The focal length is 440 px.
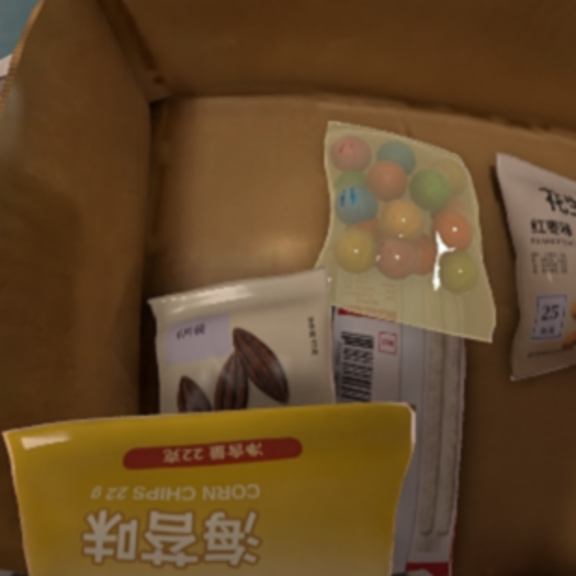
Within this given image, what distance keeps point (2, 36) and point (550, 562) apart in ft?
3.610

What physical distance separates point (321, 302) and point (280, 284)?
19mm

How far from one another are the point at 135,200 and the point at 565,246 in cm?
19.3

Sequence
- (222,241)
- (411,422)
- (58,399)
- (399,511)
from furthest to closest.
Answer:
1. (222,241)
2. (399,511)
3. (58,399)
4. (411,422)

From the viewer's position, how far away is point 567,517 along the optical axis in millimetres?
170

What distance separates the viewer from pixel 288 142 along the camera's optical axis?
0.211m

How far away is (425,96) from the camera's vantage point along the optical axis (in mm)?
217

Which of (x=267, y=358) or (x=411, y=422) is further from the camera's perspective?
(x=267, y=358)

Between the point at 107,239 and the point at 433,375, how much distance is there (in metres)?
0.144

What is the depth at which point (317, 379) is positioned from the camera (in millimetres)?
160

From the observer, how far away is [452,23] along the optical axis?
0.537 feet

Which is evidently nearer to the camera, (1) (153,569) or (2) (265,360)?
(1) (153,569)

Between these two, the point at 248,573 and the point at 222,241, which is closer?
the point at 248,573

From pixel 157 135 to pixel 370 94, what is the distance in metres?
0.112

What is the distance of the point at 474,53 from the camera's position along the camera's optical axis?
0.180 metres

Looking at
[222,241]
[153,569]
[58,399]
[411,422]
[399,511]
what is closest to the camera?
[153,569]

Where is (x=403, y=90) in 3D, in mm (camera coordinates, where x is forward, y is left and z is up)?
(216, -63, 106)

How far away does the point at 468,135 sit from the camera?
0.700ft

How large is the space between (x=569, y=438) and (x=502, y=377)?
1.98 inches

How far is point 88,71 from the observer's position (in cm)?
14.5

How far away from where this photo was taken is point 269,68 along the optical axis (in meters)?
0.206

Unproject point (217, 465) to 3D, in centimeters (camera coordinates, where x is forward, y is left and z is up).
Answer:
(7.4, 1.3, -3.2)

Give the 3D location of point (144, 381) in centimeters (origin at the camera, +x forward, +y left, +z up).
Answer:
(18.5, 6.4, -4.1)
